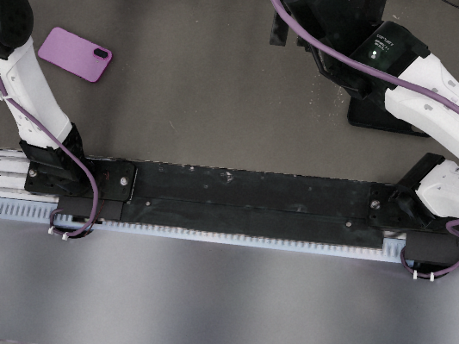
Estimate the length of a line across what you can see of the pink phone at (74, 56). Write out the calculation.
Physical size ~ 7.3 cm
Edge pixels: (67, 71), (83, 38)
Apparent size = sqrt((83 - 67)**2 + (71 - 38)**2) = 37 px
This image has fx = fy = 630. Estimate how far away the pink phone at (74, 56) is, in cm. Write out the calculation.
Distance = focal length * physical size / apparent size = 630 * 7.3 / 37 = 124.3 cm
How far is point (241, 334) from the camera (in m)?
1.02
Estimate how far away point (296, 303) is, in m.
1.01
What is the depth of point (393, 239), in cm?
102.0
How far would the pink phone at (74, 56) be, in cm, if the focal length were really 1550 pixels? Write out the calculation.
Distance = focal length * physical size / apparent size = 1550 * 7.3 / 37 = 305.8 cm
